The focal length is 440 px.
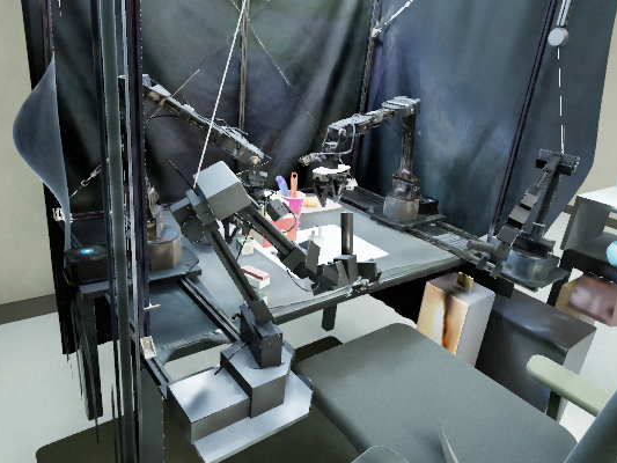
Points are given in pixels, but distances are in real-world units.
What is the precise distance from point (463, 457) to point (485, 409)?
0.17 metres

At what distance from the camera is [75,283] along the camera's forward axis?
3.300ft

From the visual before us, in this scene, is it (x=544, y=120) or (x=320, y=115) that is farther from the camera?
(x=320, y=115)

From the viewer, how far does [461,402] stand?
1.05m

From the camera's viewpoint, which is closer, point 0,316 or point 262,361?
point 262,361

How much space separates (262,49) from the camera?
1.60 m

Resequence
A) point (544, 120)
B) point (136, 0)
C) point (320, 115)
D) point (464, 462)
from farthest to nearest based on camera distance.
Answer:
point (320, 115) > point (544, 120) > point (464, 462) > point (136, 0)

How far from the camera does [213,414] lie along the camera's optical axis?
65.1cm

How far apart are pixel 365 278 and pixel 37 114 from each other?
85.3cm

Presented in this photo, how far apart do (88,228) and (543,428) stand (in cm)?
133.7

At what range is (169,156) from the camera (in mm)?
1536

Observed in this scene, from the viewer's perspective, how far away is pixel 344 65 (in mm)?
1842

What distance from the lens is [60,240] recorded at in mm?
1430

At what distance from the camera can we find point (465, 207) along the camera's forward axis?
166.4 centimetres

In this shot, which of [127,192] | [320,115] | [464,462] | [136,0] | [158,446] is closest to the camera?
[136,0]

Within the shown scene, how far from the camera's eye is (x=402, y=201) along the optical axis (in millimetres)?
1615

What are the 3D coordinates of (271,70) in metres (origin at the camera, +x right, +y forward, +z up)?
(-0.136, 1.649, 0.597)

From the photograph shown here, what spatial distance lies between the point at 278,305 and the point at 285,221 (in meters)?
0.35

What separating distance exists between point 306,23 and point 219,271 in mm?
1030

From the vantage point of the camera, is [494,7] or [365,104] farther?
[365,104]

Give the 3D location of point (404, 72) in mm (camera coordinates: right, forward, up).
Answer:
(382, 1749, 632)

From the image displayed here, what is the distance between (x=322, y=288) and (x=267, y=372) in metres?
0.18

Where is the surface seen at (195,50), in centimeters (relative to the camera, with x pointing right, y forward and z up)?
(-36.7, 146.0, 58.9)
